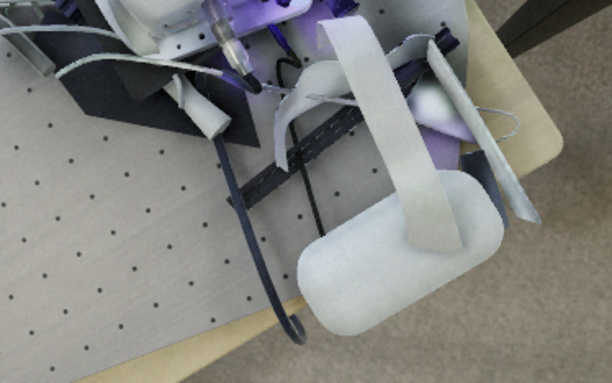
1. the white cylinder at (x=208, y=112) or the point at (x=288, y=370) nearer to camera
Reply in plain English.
Of the white cylinder at (x=208, y=112) and the point at (x=288, y=370), nearest the camera position is the white cylinder at (x=208, y=112).
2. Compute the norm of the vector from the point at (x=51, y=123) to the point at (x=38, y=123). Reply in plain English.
The distance from the point at (x=51, y=123) to the point at (x=38, y=123) is 1.3 cm.
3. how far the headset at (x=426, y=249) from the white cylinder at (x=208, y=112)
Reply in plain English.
Measured point to point, the headset at (x=426, y=249) and the white cylinder at (x=208, y=112) are 22.7 cm apart.
